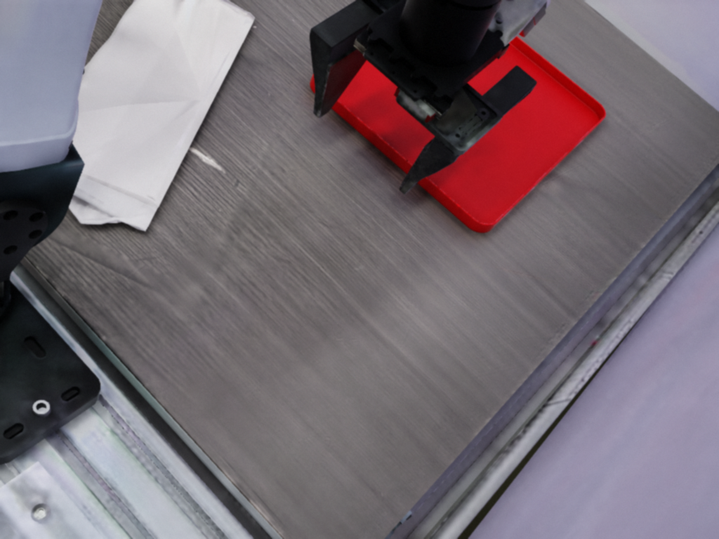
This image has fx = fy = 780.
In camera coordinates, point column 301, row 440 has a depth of 0.479 meters.
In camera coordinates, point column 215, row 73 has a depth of 0.620 meters.
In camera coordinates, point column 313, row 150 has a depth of 0.621 meters.
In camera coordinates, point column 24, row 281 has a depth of 0.492 meters.
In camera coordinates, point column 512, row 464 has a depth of 0.575 meters.
